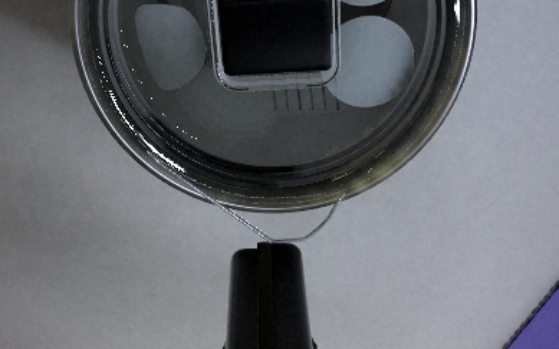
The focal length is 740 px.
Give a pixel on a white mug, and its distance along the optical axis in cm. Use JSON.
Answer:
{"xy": [439, 117], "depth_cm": 16.7}

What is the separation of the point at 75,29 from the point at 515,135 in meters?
0.173

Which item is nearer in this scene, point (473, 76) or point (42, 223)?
point (473, 76)

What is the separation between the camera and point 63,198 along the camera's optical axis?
284 mm

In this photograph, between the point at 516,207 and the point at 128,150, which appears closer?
the point at 128,150

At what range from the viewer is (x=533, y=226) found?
0.288m

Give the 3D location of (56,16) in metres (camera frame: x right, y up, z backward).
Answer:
(-0.077, 0.055, -0.253)

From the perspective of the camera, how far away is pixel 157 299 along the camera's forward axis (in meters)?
0.305

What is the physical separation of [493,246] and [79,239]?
0.538ft

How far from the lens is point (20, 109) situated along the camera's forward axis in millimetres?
268

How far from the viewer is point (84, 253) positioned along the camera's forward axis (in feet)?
0.968

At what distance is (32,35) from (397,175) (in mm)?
142

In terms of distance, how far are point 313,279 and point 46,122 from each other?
0.398 feet

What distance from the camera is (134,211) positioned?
287 millimetres

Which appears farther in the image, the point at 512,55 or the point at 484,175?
the point at 484,175

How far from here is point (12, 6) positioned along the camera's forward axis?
252mm

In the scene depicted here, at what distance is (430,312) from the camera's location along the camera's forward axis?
12.07 inches

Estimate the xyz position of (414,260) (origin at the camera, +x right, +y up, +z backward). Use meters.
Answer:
(0.054, -0.034, -0.296)
